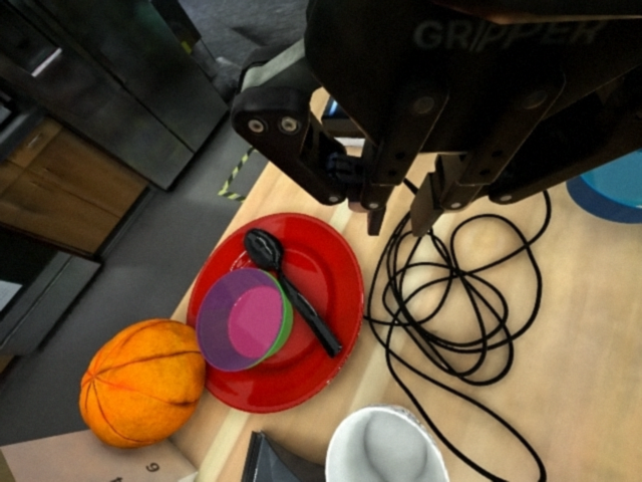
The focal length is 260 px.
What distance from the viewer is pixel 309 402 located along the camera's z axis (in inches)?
11.90

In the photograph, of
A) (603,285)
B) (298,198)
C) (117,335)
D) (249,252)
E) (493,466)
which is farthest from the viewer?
(298,198)

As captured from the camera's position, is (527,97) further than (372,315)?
No

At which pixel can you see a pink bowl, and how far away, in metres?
[237,328], 0.355 metres

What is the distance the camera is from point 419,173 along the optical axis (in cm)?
37.5

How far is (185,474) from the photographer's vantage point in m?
0.30

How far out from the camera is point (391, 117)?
7.1 cm

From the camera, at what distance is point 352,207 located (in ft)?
0.43

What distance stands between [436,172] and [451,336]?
0.741 feet

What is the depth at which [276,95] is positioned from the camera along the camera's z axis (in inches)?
2.87

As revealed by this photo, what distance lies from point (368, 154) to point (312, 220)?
0.27 metres

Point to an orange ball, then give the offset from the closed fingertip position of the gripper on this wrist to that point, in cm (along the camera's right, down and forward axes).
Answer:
(144, 380), offset (-22.9, 15.6, 10.9)

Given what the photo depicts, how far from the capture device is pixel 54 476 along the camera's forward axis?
233 millimetres

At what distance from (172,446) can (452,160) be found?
44.0 cm

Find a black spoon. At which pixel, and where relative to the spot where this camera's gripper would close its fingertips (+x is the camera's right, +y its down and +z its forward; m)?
(255, 243), offset (-0.143, 0.015, 0.221)

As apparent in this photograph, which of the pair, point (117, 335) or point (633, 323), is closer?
point (633, 323)

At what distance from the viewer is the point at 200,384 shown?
12.34 inches

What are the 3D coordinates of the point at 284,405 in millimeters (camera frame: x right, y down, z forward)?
(-40, 179, 286)

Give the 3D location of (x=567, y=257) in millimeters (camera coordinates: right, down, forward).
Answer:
(261, 18, 277)

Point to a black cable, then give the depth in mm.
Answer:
(418, 327), 280 mm

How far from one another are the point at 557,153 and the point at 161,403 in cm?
37.4
